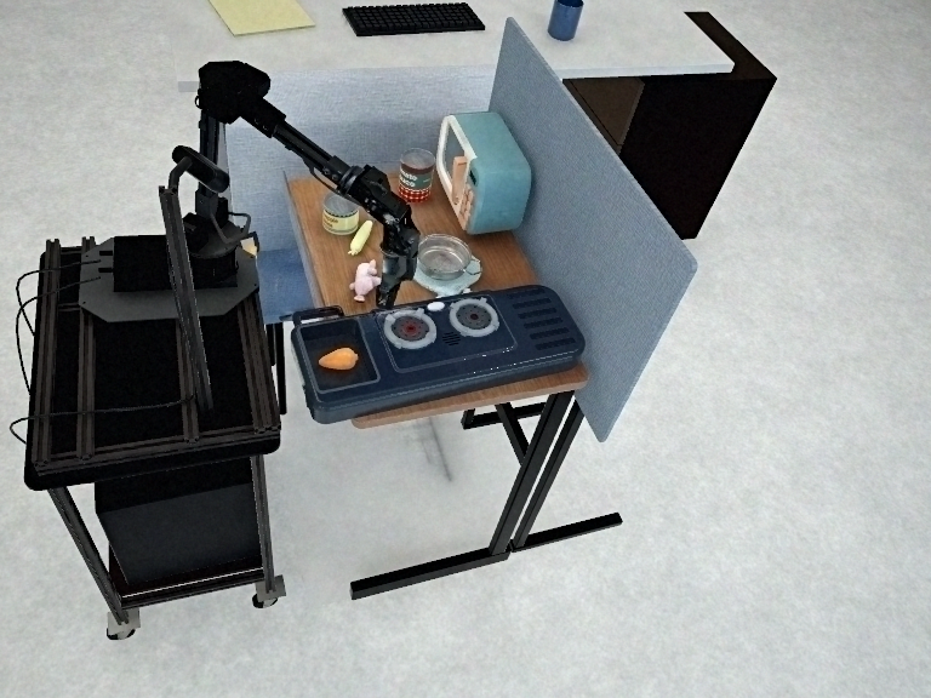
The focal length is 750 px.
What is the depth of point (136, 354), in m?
1.225
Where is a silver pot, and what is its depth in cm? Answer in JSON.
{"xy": [449, 255], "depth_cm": 137.4}
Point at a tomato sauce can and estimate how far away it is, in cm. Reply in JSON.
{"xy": [415, 165], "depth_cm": 142.3}
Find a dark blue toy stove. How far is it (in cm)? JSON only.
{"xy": [458, 349], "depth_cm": 117.7}
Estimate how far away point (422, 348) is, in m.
1.167
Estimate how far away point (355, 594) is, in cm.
165.7
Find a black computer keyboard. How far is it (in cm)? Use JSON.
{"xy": [366, 16], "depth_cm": 193.0}
